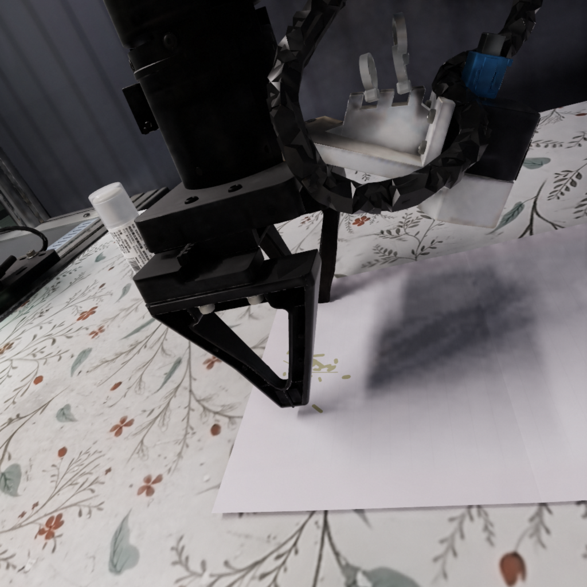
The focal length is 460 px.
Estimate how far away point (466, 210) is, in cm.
18.0
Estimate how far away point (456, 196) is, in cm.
17.7
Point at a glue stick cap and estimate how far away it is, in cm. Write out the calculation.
Pixel: (113, 204)
Edge pixels: (102, 187), (124, 224)
Apparent size = √((124 − 102)² + (224 − 187)²) = 43 px
True size ≈ 3.2 cm
Depth = focal length × true size / apparent size = 460 × 3.2 / 43 = 34.2 cm
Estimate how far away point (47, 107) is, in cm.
69.2
